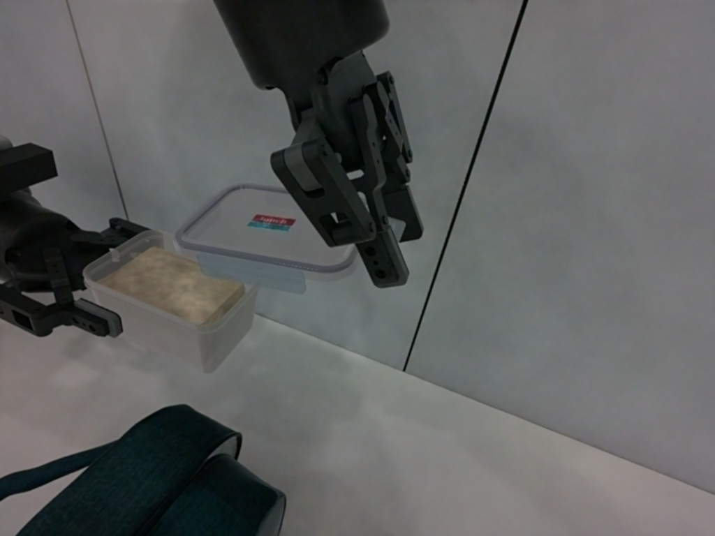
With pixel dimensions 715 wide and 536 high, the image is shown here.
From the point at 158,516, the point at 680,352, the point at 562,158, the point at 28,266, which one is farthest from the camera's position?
the point at 680,352

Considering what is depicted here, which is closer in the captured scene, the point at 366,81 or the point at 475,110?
the point at 366,81

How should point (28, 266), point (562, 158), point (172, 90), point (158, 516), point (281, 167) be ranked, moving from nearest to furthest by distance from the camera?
point (281, 167), point (158, 516), point (562, 158), point (28, 266), point (172, 90)

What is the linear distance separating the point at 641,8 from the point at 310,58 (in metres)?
0.217

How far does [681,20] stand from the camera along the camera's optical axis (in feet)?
0.830

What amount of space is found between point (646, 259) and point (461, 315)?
0.562 ft

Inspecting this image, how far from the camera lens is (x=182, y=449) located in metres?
0.244

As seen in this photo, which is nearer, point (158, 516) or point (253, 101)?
point (158, 516)

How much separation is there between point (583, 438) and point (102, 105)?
2.132 feet

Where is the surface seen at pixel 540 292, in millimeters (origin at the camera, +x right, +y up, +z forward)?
(171, -23, 394)

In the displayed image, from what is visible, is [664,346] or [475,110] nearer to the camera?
[475,110]

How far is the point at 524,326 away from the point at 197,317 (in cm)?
30.7

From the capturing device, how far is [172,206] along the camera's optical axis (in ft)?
1.665

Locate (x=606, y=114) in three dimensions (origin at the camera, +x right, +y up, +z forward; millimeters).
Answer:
(174, 107, 294)

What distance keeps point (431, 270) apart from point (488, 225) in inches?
3.00

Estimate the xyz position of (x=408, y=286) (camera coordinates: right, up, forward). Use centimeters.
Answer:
(5.4, -2.0, 44.7)

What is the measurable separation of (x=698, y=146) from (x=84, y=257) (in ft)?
1.593

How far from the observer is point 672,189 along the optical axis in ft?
1.004

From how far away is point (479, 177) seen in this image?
35.2 centimetres

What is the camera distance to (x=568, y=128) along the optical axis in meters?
0.308

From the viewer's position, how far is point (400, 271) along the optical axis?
24.4 centimetres

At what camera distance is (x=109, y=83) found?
43.5cm

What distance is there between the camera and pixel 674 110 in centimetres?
27.9
